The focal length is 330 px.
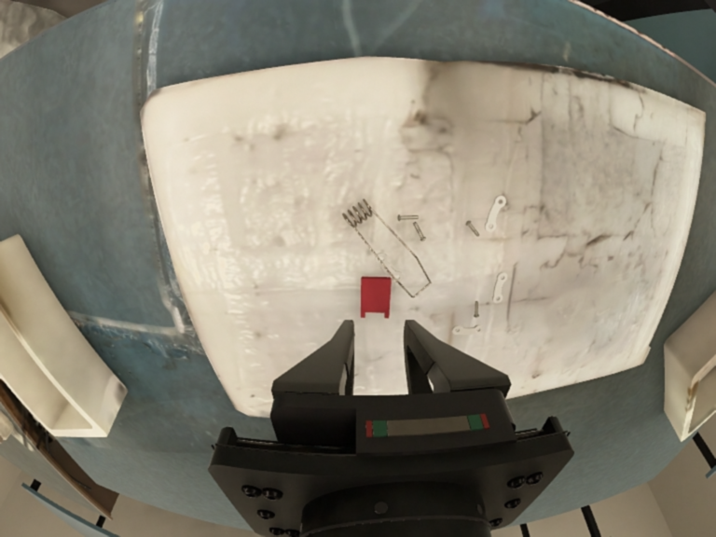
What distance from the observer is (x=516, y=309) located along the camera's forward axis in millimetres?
200

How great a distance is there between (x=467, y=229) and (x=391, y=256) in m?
0.045

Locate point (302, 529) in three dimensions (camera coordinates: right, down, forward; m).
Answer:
(-0.015, 0.072, 0.071)

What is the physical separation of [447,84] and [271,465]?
0.168m

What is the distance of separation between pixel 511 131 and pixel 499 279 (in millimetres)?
86

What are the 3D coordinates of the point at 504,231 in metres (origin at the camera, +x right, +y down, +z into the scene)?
(0.084, -0.021, 0.175)

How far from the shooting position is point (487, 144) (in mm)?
153

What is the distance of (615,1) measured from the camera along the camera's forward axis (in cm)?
19.0

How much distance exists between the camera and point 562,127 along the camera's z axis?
14.8 centimetres

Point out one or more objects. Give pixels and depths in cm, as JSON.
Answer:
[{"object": "red plate", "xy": [369, 286], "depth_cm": 18.6}, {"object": "white bin", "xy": [36, 369], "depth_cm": 25.1}]

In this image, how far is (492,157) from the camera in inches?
6.15

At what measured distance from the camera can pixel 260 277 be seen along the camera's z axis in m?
0.189

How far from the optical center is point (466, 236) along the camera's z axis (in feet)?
0.579

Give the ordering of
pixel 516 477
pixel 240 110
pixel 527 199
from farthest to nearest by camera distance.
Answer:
pixel 527 199
pixel 240 110
pixel 516 477

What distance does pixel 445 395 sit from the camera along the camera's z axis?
8.9cm

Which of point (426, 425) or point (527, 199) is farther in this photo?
point (527, 199)

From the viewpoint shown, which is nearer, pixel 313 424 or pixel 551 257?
pixel 313 424

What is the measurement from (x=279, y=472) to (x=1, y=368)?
0.411 m
